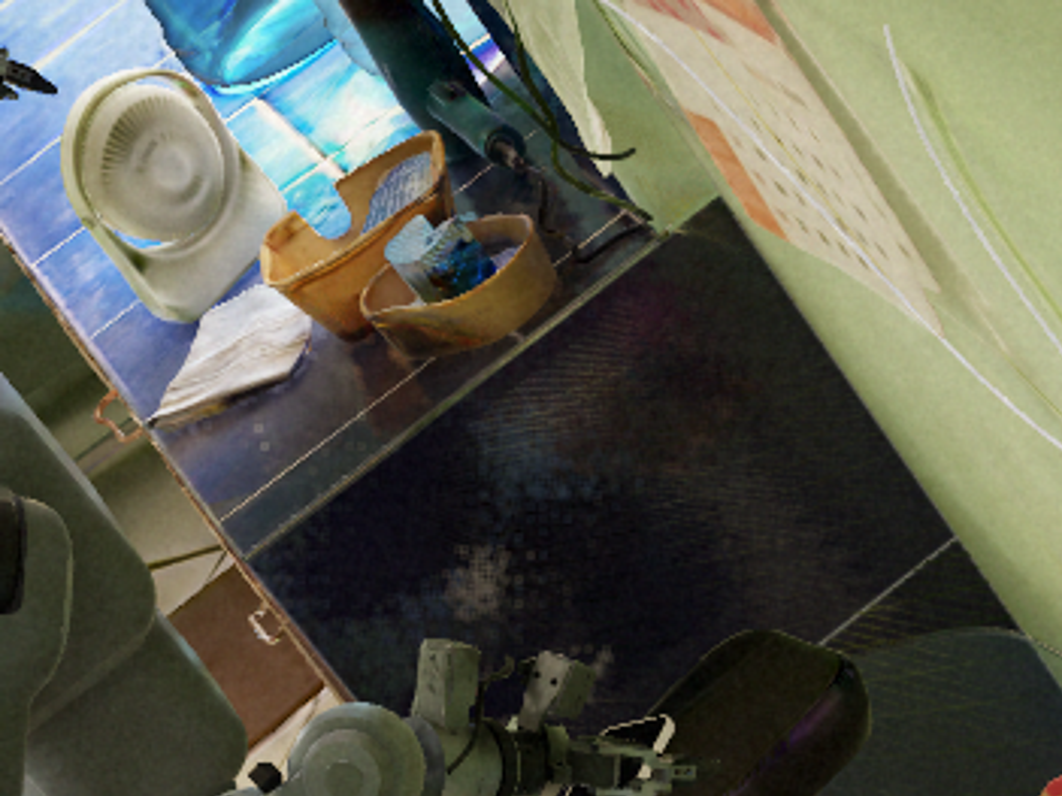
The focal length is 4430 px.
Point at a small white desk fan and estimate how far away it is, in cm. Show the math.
Pixel: (110, 174)
Edges: (89, 87), (238, 281)
Size in the image = √((238 − 89)² + (281 − 87)²) = 245 px
Real size ≈ 23.4 cm
Depth = focal length × real size / size in the image = 4430 × 23.4 / 245 = 423.1 cm
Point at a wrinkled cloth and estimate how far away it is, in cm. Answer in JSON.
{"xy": [240, 355], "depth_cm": 411.0}
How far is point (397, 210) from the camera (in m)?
4.00
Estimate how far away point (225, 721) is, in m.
3.45
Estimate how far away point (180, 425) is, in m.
4.08
